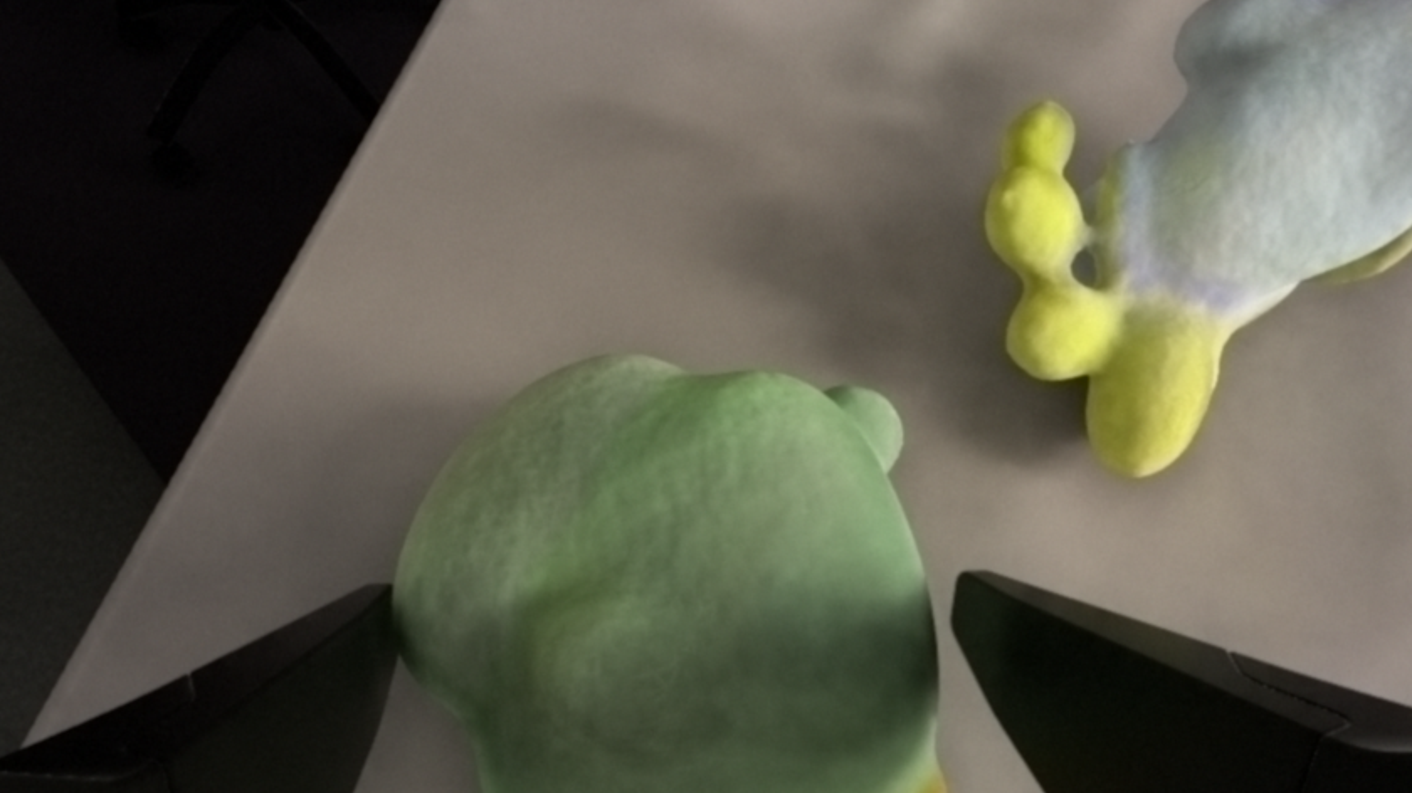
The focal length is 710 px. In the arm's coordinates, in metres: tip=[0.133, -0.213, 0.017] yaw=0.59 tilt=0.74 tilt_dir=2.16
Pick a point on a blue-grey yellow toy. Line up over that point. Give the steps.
Blue-grey yellow toy: at (1194, 219)
Spot straight below the gripper: (660, 651)
Gap right in the picture ≈ 0.103 m
Gap up in the picture ≈ 0.072 m
Picture right, in the arm's axes = (cos(yaw), sin(yaw)) = (cos(0.59), sin(0.59)) = (0.831, 0.556)
Picture up, in the arm's axes = (-sin(yaw), cos(yaw)) = (-0.556, 0.831)
Move = gap right × picture right + gap up × picture up = 0.103 × (0.831, 0.556) + 0.072 × (-0.556, 0.831) = (0.046, 0.117) m
Goal = tip + move = (0.133, -0.213) + (0.046, 0.117) = (0.179, -0.096) m
Distance to move = √(0.046² + 0.117²) = 0.126 m
Lined up before moving (within 0.02 m)? 0.126 ≥ 0.02, so no
